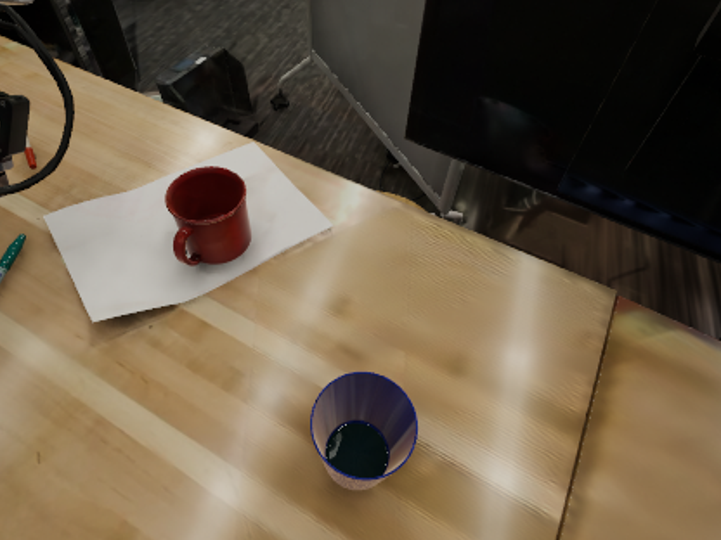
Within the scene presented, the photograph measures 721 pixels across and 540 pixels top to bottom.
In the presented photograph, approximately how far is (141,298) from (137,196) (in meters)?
0.17

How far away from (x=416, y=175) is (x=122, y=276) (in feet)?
4.43

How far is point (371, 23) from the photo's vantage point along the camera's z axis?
1631 mm

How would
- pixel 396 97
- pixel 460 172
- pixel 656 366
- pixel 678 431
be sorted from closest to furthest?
pixel 678 431, pixel 656 366, pixel 460 172, pixel 396 97

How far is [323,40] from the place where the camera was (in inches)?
80.24

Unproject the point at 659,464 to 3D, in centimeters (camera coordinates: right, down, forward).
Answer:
(27.8, 18.2, 43.2)

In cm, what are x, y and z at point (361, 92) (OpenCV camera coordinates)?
(-0.1, -74.8, 188.6)

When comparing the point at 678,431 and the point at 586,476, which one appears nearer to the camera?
the point at 586,476

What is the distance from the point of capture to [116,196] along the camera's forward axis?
57.9 centimetres

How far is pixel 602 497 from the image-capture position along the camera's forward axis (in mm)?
411

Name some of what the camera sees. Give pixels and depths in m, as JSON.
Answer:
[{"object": "red mug", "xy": [208, 212], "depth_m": 0.560}, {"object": "blue cup", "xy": [385, 424], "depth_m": 0.408}]

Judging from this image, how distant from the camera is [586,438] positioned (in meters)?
0.44

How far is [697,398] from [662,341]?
0.07 m

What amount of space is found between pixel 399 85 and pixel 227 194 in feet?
4.10

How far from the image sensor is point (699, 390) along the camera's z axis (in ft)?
1.57

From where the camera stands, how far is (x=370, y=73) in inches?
69.57

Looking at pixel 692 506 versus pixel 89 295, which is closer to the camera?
pixel 692 506

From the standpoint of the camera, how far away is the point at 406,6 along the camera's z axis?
4.656ft
